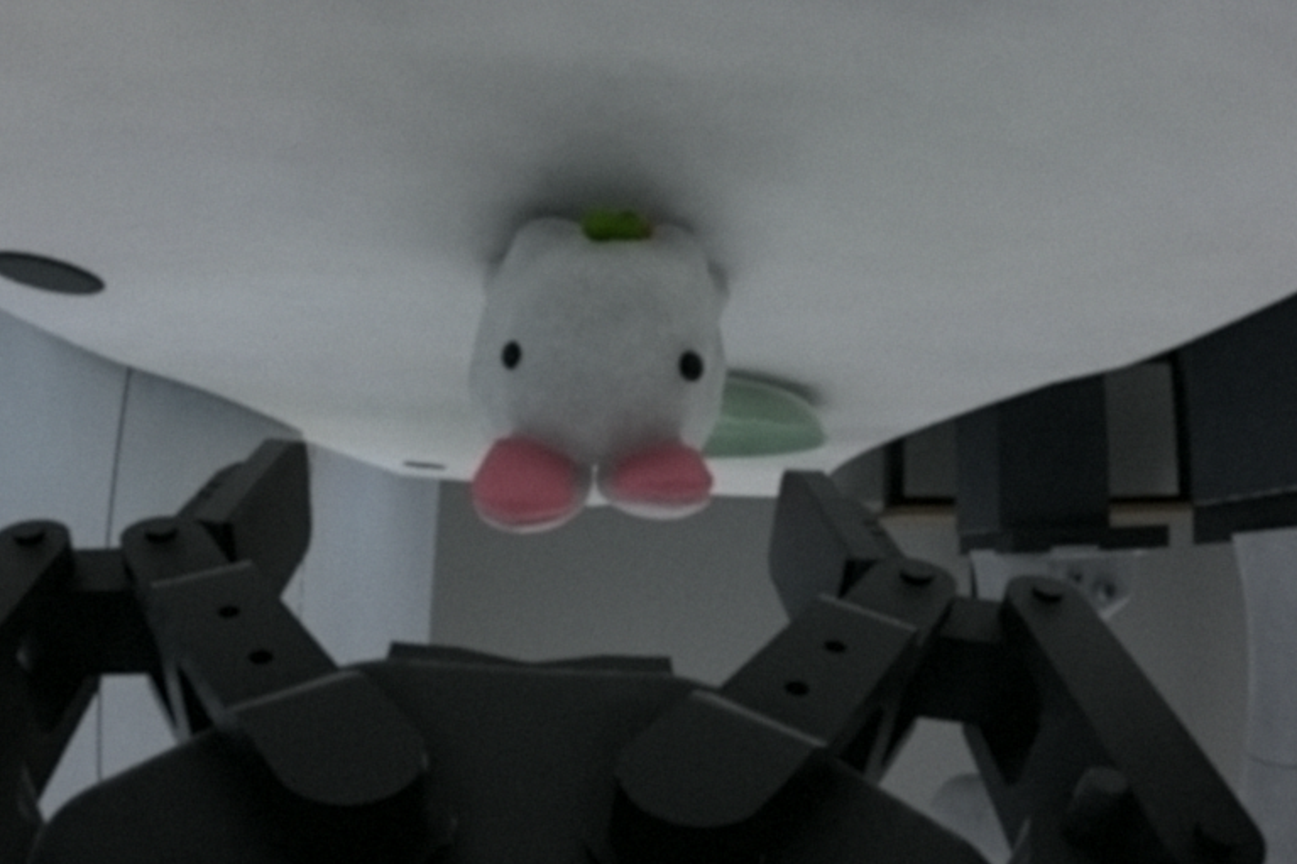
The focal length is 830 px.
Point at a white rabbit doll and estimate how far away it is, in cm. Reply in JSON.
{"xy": [589, 408], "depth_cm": 19.2}
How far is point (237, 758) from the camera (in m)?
0.06
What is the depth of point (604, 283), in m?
0.19
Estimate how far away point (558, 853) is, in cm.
5.7
